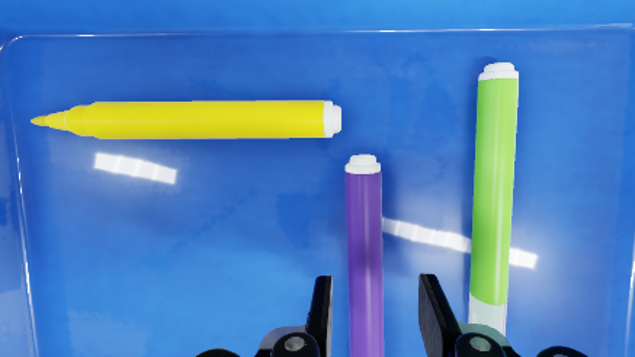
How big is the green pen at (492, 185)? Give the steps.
Real size ~ 9.9 cm
Edges: (486, 303), (499, 62)
Size in pixels = sqrt((499 - 486)**2 + (303 - 62)**2) = 241 px
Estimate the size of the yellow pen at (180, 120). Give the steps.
Real size ~ 12.6 cm
Edges: (30, 121), (341, 119)
Size in pixels = sqrt((341 - 30)**2 + (121 - 119)**2) = 311 px
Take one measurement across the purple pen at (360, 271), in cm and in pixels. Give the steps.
Real size ~ 1.5 cm
Edges: (347, 272), (381, 271)
Size in pixels = sqrt((381 - 347)**2 + (272 - 271)**2) = 34 px
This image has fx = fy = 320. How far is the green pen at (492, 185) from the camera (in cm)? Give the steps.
Depth = focal length * real size / size in pixels = 320 * 9.9 / 241 = 13.1 cm
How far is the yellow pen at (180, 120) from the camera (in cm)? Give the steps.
Depth = focal length * real size / size in pixels = 320 * 12.6 / 311 = 13.0 cm
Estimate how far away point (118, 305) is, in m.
0.149
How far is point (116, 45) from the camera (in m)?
0.136
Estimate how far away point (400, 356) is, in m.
0.153
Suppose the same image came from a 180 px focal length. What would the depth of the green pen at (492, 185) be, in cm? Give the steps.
Depth = focal length * real size / size in pixels = 180 * 9.9 / 241 = 7.4 cm
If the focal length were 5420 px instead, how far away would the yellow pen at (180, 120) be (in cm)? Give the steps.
Depth = focal length * real size / size in pixels = 5420 * 12.6 / 311 = 219.6 cm
